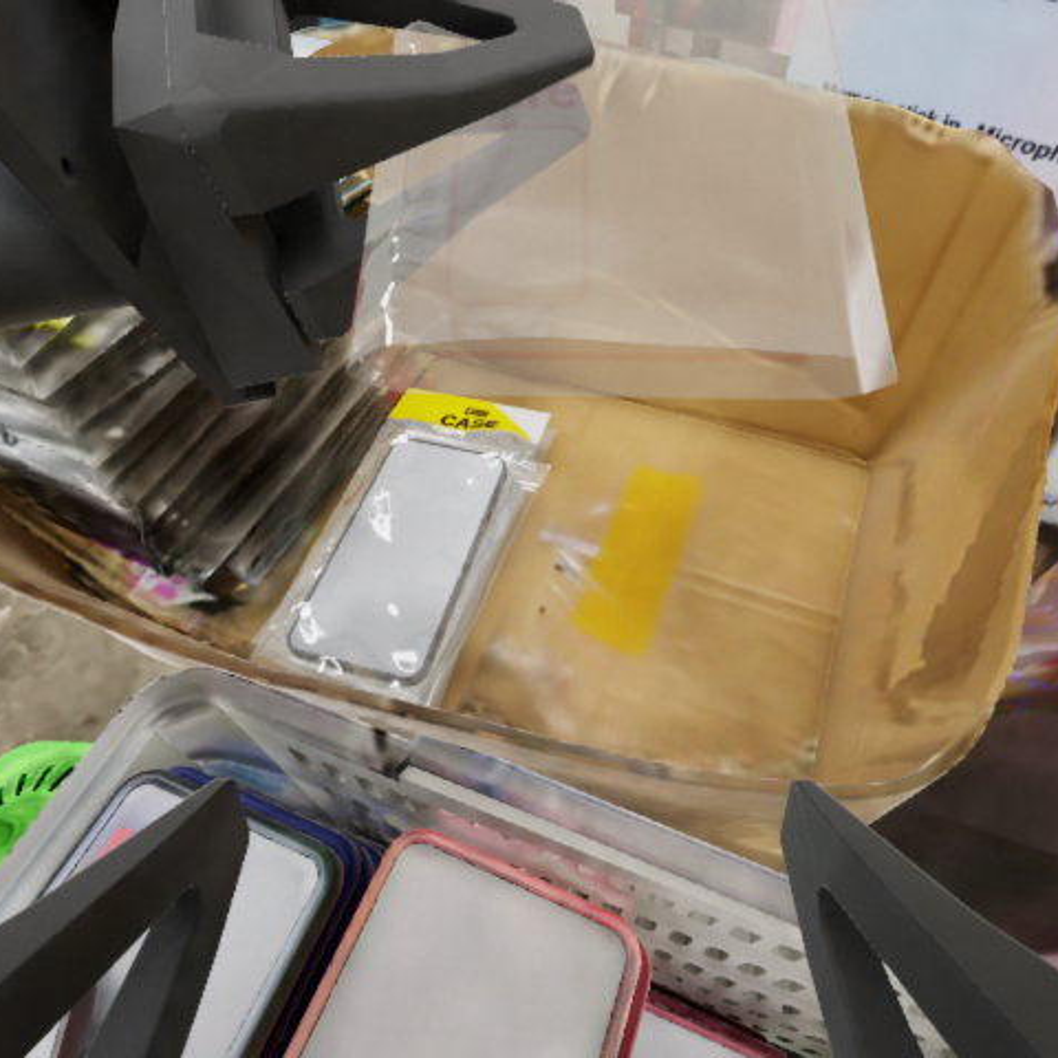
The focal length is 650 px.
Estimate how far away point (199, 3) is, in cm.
10.8
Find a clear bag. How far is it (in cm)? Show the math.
Position in the image: (724, 243)
Edge pixels: (370, 199), (864, 199)
Apparent span = 864 - 370 = 494 px
Real span: about 9.4 cm
Depth = focal length * real span / apparent span = 650 * 9.4 / 494 = 12.4 cm
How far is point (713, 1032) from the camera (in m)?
0.285
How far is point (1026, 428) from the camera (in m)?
0.274
